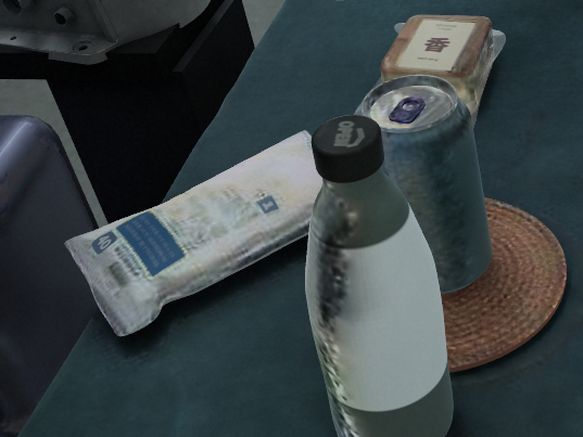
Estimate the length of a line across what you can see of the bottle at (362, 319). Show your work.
Real span ≈ 6.4 cm
Edges: (311, 329), (441, 305)
Span in the image = √((441 - 311)² + (329 - 305)²) = 132 px
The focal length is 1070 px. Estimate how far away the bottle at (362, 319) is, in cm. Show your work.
Distance from the camera = focal length × real span / span in the image = 1070 × 6.4 / 132 = 51.9 cm
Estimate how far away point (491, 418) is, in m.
0.583
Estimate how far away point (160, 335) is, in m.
0.671
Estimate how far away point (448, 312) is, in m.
0.640
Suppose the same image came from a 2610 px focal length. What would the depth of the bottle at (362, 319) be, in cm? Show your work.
Distance from the camera = focal length × real span / span in the image = 2610 × 6.4 / 132 = 126.5 cm
